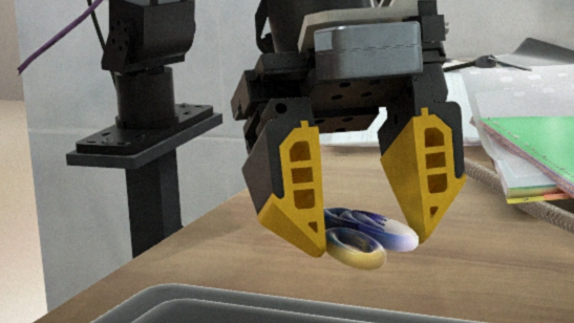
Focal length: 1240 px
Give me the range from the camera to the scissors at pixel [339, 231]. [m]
Maybe 0.627 metres.
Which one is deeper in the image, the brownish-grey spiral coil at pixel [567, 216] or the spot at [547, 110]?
Probably the spot at [547, 110].
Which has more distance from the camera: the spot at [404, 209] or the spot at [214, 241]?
The spot at [214, 241], it's more distant.
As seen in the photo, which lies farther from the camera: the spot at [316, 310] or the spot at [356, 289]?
The spot at [356, 289] is the farther one.
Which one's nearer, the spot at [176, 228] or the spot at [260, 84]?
It's the spot at [260, 84].
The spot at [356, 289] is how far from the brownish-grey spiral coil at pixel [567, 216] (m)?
~0.204 metres
